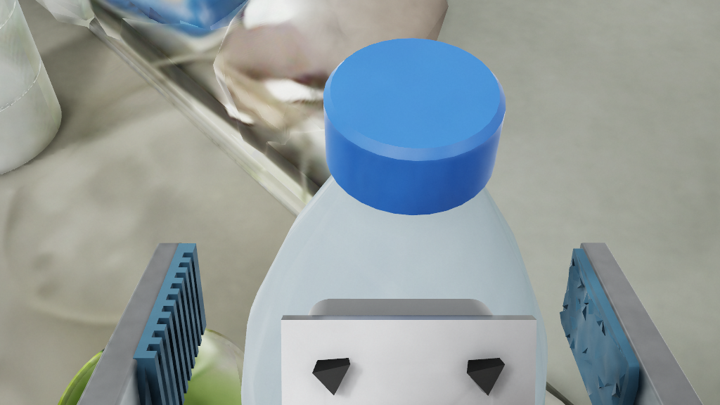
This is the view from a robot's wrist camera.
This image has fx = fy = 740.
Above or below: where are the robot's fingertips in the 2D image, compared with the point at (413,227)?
In the 2D image, the robot's fingertips are below the point at (413,227).
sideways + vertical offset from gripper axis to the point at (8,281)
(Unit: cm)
Shift 21.6 cm left and 15.2 cm down.
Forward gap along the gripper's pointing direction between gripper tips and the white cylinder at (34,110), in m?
0.317 m forward.
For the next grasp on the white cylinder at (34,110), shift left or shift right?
For the white cylinder at (34,110), it's left.
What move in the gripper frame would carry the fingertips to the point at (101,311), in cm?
It's 15.5 cm left, 15.9 cm down and 19.8 cm forward.
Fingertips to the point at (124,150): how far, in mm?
That's about 383 mm.
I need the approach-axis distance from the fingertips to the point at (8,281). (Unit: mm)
Close to 218 mm.
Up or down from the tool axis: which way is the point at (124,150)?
Move down.
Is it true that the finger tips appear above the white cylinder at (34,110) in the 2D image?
No.
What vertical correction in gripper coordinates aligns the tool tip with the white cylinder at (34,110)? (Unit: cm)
You'd move 8.2 cm down.
